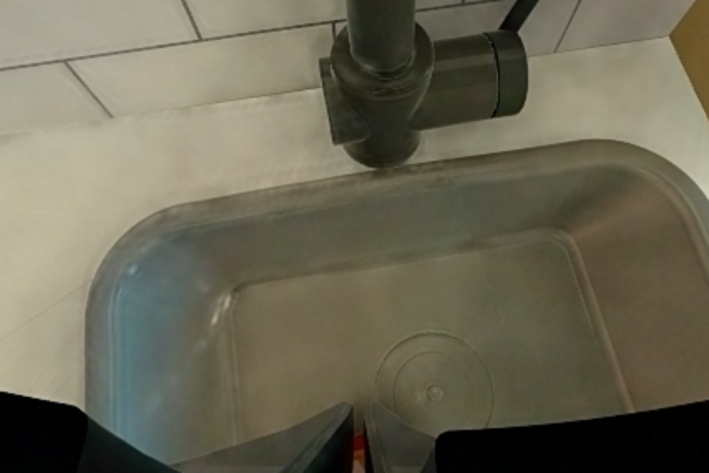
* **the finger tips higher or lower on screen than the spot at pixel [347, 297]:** Lower.
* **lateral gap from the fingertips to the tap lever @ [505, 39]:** 4.9 cm right.
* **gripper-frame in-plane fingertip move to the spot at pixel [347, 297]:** 1.0 cm left, 6.2 cm down.
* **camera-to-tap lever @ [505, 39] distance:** 17.4 cm.
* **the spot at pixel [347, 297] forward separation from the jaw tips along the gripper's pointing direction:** 12.9 cm.
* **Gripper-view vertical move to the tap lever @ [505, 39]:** Up.
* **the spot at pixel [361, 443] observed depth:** 20.0 cm.
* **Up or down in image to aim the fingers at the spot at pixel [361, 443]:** Down.
